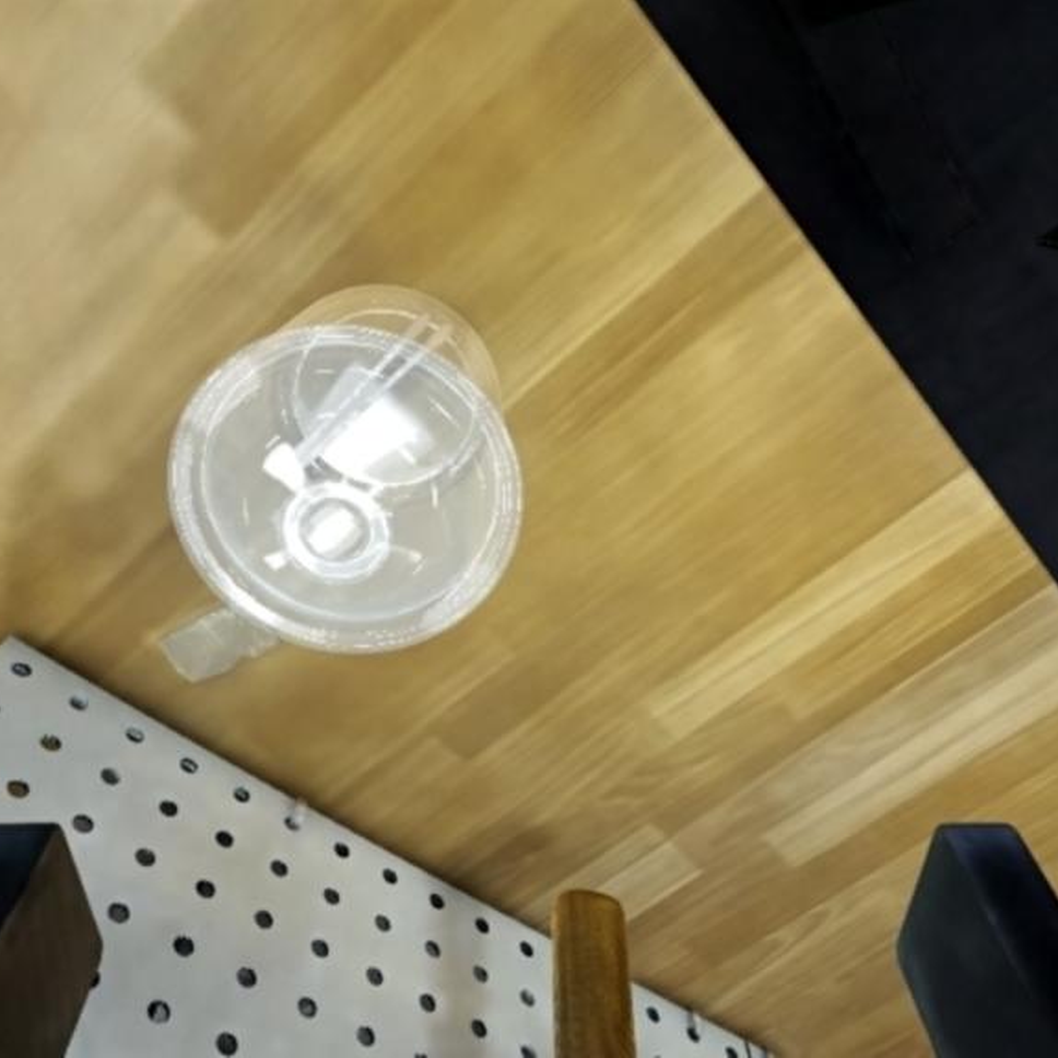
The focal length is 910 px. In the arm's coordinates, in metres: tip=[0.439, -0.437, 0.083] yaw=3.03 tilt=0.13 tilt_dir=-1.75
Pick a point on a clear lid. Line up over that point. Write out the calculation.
Clear lid: pixel (406, 452)
Where the gripper would land: (494, 423)
Gap right in the image ≈ -0.022 m
Gap up in the image ≈ -0.003 m
Image right, in the arm's axes = (cos(yaw), sin(yaw)) = (cos(3.03), sin(3.03)) = (-0.994, 0.111)
Image up, in the arm's axes = (-sin(yaw), cos(yaw)) = (-0.111, -0.994)
Move = gap right × image right + gap up × image up = -0.022 × (-0.994, 0.111) + (-0.003) × (-0.111, -0.994) = (0.022, 0.001) m
Target = tip + move = (0.439, -0.437) + (0.022, 0.001) = (0.461, -0.436) m
Distance to move = √(0.022² + 0.001²) = 0.022 m
Lined up already (within 0.02 m)? 0.022 ≥ 0.02, so no
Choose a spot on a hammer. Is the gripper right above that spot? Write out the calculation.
Hammer: pixel (605, 979)
Where the gripper would land: (494, 423)
Gap right in the image ≈ 0.038 m
Gap up in the image ≈ -0.208 m
Image right, in the arm's axes = (cos(yaw), sin(yaw)) = (cos(3.03), sin(3.03)) = (-0.994, 0.111)
Image up, in the arm's axes = (-sin(yaw), cos(yaw)) = (-0.111, -0.994)
Move = gap right × image right + gap up × image up = 0.038 × (-0.994, 0.111) + (-0.208) × (-0.111, -0.994) = (-0.015, 0.211) m
Target = tip + move = (0.439, -0.437) + (-0.015, 0.211) = (0.424, -0.226) m
Distance to move = √((-0.015)² + 0.211²) = 0.212 m
Lined up (within 0.02 m)? 0.212 ≥ 0.02, so no
